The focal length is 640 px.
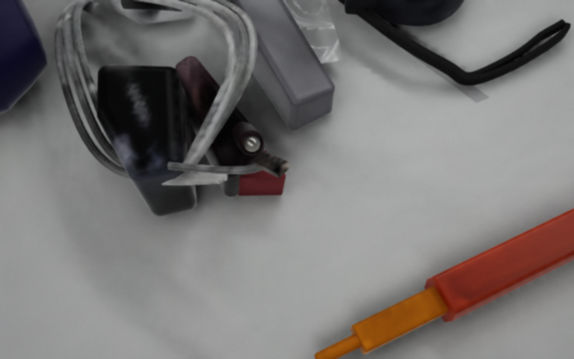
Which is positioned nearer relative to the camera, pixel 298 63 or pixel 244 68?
pixel 244 68

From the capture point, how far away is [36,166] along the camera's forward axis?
299mm

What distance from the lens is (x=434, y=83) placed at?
12.98 inches

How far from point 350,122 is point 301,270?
80 millimetres

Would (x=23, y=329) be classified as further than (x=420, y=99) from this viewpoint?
No

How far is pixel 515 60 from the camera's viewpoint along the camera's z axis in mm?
329

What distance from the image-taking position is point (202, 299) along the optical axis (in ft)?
0.902

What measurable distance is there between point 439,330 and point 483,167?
0.277 ft

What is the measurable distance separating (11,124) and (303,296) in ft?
0.531

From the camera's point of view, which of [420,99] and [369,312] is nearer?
[369,312]

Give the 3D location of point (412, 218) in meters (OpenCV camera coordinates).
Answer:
(0.058, 0.018, 0.296)

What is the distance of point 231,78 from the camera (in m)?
0.255

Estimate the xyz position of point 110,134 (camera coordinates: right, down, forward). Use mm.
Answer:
(-70, -18, 255)

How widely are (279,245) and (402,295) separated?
0.058 meters

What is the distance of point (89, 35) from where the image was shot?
333mm

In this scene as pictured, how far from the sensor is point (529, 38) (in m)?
0.345

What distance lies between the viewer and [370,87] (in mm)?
327

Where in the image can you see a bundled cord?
(154,123)
